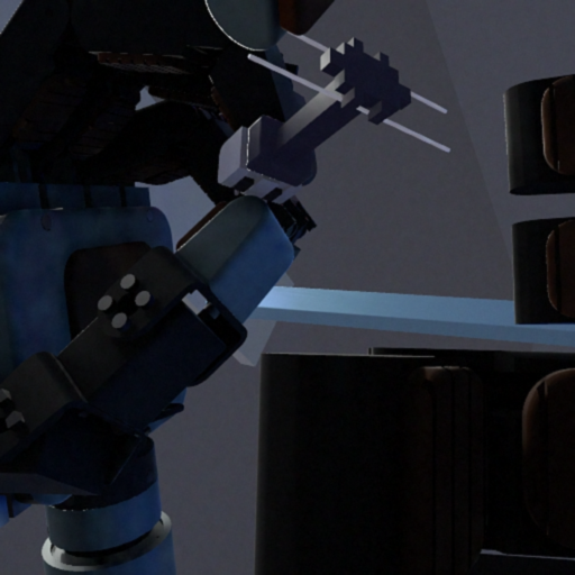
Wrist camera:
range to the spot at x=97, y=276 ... 20.8 centimetres.
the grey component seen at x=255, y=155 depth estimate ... 14.0 centimetres.
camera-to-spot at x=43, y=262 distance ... 18.6 centimetres.
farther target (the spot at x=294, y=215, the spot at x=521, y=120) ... The spot at x=294, y=215.
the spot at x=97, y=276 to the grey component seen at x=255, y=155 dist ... 9.2 centimetres.
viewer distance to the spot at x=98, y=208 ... 21.9 centimetres.
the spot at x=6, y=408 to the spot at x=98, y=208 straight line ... 9.9 centimetres.
